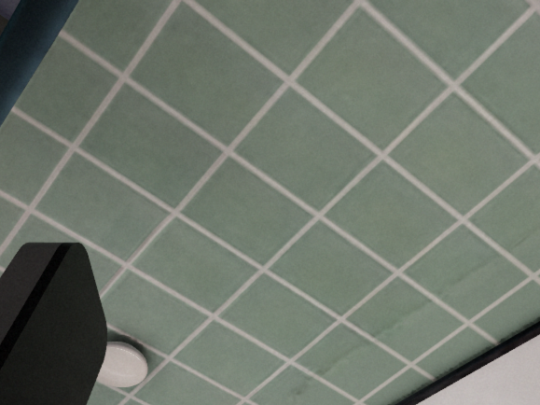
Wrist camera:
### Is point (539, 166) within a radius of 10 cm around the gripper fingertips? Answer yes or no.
no

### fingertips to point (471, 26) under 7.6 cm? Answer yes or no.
no

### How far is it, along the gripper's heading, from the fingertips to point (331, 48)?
Depth-wise, along the approach, point (331, 48) lies in front of the fingers by 14.9 cm.

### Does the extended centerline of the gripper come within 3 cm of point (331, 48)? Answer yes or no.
yes

